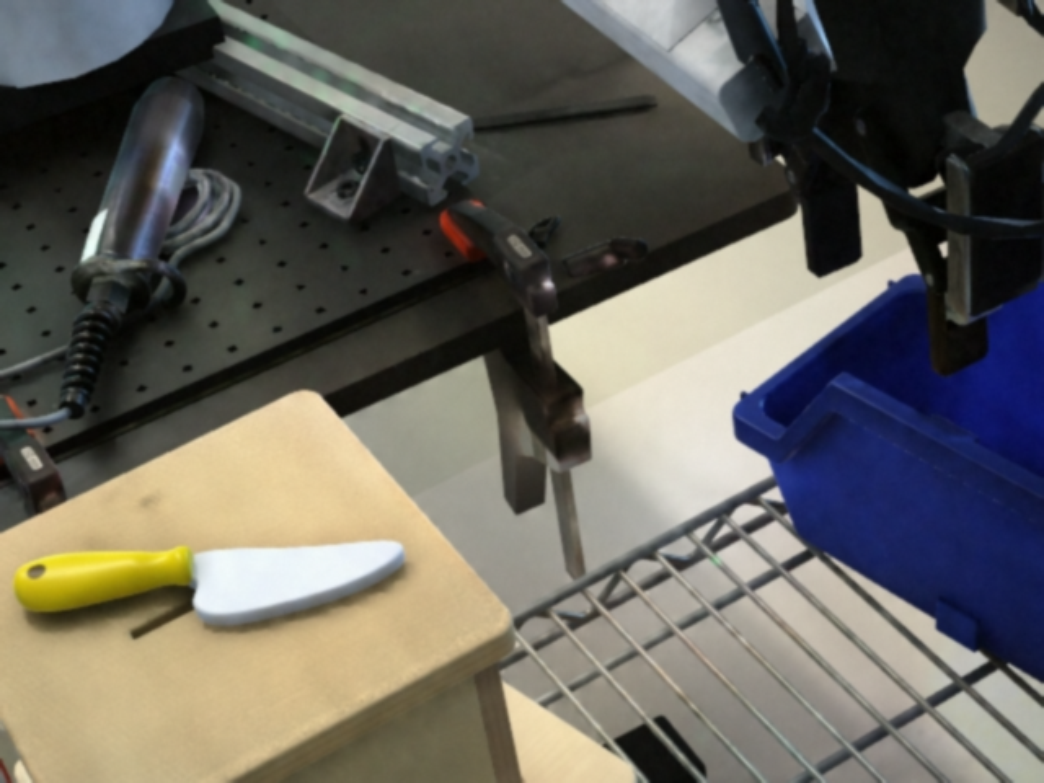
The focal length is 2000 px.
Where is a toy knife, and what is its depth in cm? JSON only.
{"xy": [287, 583], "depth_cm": 63.7}
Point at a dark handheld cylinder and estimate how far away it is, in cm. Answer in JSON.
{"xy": [119, 256], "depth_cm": 104.1}
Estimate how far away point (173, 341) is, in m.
1.041
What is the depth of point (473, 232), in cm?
104.6
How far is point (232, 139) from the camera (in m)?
1.182
